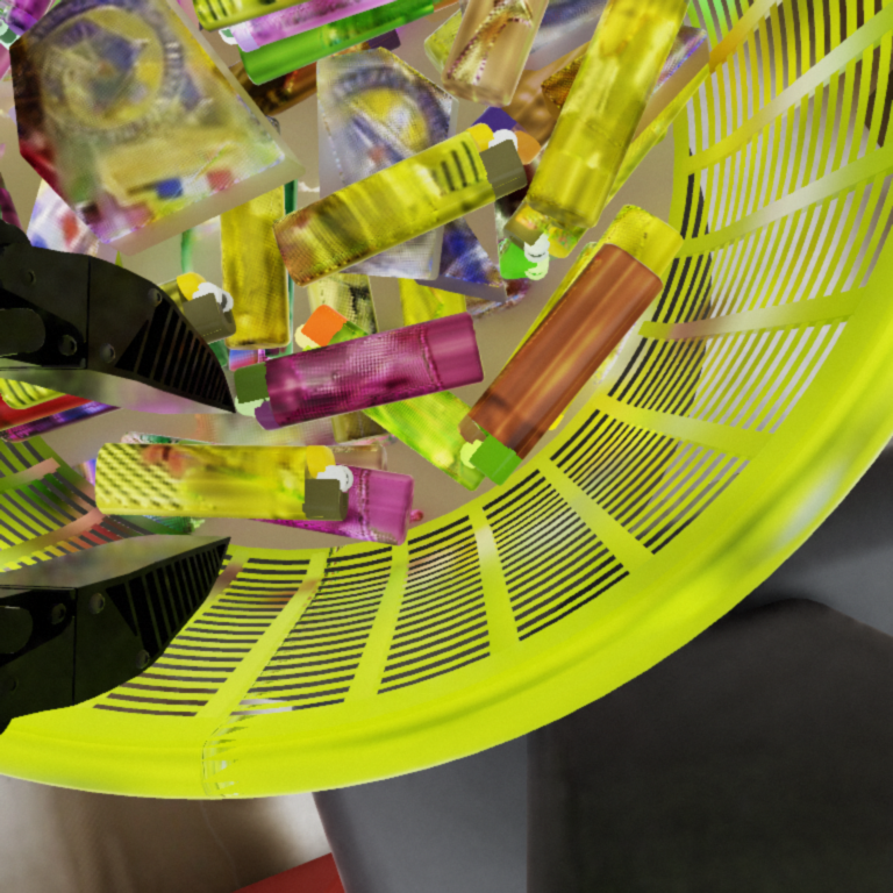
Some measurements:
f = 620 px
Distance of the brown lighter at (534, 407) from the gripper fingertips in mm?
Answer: 102
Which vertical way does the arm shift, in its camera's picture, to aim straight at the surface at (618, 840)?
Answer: down
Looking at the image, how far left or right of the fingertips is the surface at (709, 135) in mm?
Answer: 156 right
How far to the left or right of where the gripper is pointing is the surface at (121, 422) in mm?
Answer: 53 left
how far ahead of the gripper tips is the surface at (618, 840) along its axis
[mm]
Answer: 22
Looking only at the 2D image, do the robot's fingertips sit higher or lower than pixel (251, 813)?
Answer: higher
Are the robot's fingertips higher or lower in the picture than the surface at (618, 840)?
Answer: higher
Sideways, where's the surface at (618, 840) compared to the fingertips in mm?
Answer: 123 right
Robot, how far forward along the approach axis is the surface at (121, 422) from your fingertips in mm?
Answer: 43
